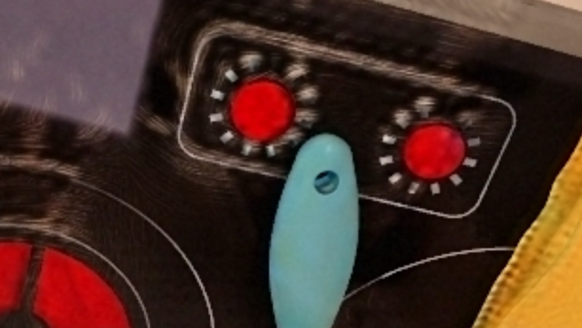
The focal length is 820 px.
Let me know whether pixel <355, 8> is farther from the camera than 60mm. Reply YES or NO.
Answer:
YES
Give the depth of pixel <374, 25> relative to the camera.
Answer:
Along the camera's viewing axis, pixel <374, 25> is 160mm out.
How long would a straight line from pixel <251, 126> to pixel <355, 8> be?
Answer:
From pixel <251, 126> to pixel <355, 8> it is 31mm.
what is distance between pixel <4, 327> and pixel <12, 237>
Answer:
The 3D distance between pixel <4, 327> and pixel <12, 237> comes to 25mm.
Where along the depth axis is pixel <234, 156>, counting from the camera?
Answer:
Seen from the camera, pixel <234, 156> lies at a depth of 171mm.
In the actual world, pixel <61, 230> is how far from pixel <234, 156>?
Answer:
The distance separating pixel <61, 230> and pixel <234, 156> is roughly 42mm.
So how far away from us is pixel <61, 230> in this picture?
Answer:
The camera is separated from pixel <61, 230> by 176mm.
At what distance from the camera does pixel <12, 237> appear?
Answer:
The estimated depth of pixel <12, 237> from the camera is 176mm.
